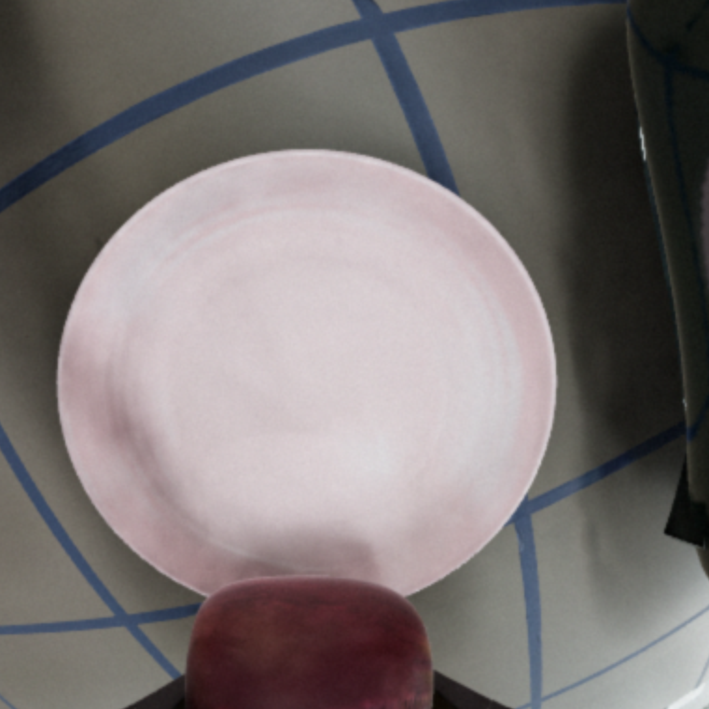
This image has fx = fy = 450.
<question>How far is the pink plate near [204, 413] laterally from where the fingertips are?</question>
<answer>4.6 cm left to line up with the pink plate near [204, 413].</answer>
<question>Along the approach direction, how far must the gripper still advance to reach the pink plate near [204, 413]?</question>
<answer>Roughly 7.0 cm.</answer>
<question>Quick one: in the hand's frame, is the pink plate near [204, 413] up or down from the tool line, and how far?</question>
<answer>The up/down move of the end effector in its own frame that lines it up with the pink plate near [204, 413] is 7.7 cm up.</answer>
